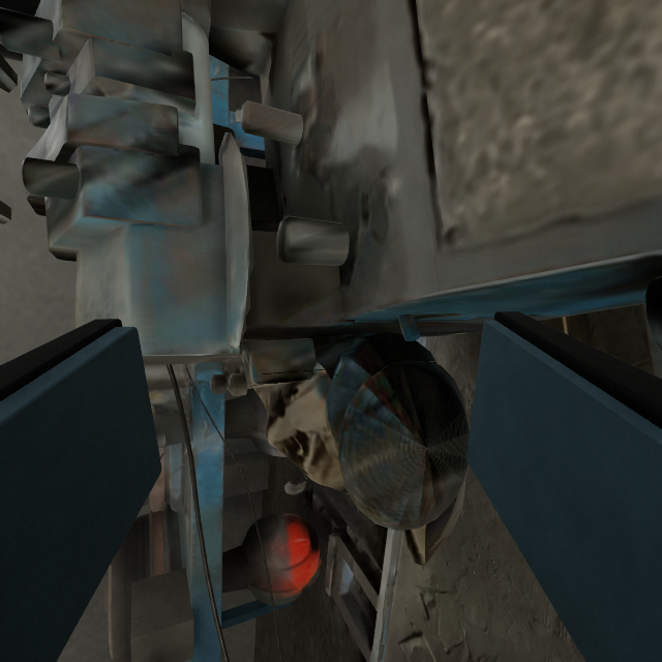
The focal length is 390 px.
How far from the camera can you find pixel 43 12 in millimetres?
176

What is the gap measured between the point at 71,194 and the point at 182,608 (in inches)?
58.07

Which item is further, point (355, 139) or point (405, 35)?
point (355, 139)

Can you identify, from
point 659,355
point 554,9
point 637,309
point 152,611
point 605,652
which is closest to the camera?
point 605,652

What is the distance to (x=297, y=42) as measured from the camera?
0.245 m

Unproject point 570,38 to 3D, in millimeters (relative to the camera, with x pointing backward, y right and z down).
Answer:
(-117, 72, -88)

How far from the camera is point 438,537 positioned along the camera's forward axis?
21.4 centimetres

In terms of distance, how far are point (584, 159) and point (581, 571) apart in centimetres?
11.5

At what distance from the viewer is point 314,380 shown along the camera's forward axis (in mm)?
199

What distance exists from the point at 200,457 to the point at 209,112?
109.0cm

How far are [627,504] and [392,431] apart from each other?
148 mm

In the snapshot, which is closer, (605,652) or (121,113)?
(605,652)

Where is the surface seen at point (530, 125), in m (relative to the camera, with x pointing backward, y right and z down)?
(-0.124, 0.064, -0.066)

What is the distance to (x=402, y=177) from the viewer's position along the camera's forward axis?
0.158 meters

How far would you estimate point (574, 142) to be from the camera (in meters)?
0.116

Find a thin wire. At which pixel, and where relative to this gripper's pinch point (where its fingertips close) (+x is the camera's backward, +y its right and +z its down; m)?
(197,511), offset (-0.297, -0.124, 0.159)

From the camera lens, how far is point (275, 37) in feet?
0.912

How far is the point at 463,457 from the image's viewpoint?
20.4 centimetres
